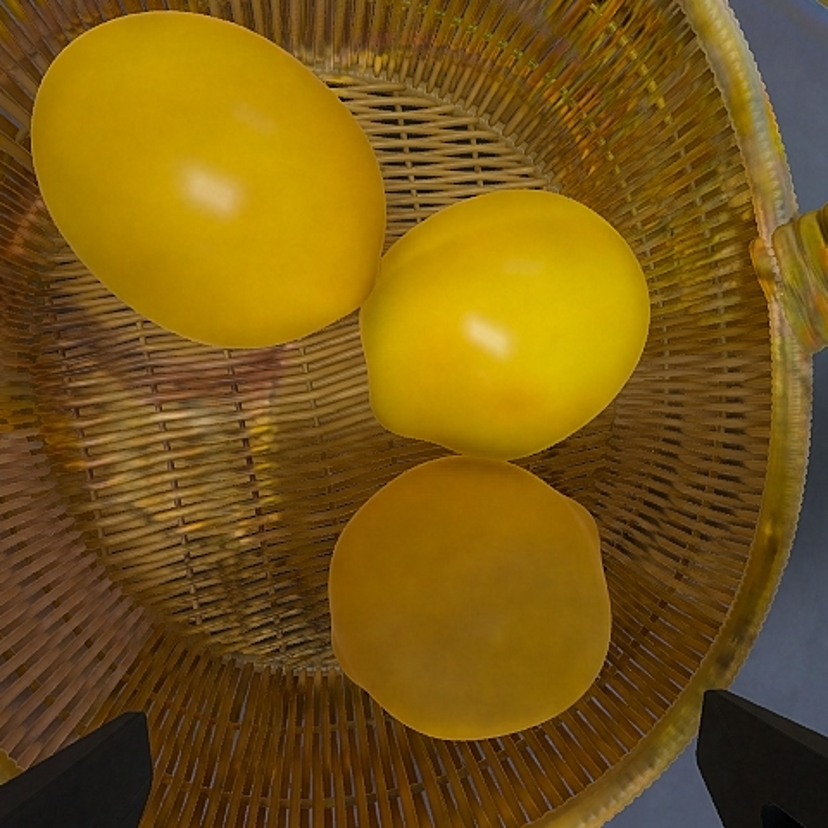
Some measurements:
Input: Would you need to slide right to line up with the yellow citrus fruit at (x=461, y=578)? (yes/no)
Output: Yes
Input: Measure the sideways offset of point (x=242, y=278) from the jaws. Use meters. Roughly is fine. Digits only. Positive means right.
Output: -0.04
Input: How far does the TCP still need to travel forward to reach the level of the yellow citrus fruit at (x=461, y=578)? Use meters. Roughly is fine. Digits only.
Output: 0.04
Input: Identify whether point (x=595, y=482) is left or right of the gripper in the image.
Output: right
Input: I need the approach-axis distance from the fingertips to point (x=595, y=482). Use meters. Roughly is fine. Digits only.
Output: 0.12
Input: In this picture, how far from the camera is point (x=242, y=278)? Use meters. Roughly is fine. Digits only.
Output: 0.11
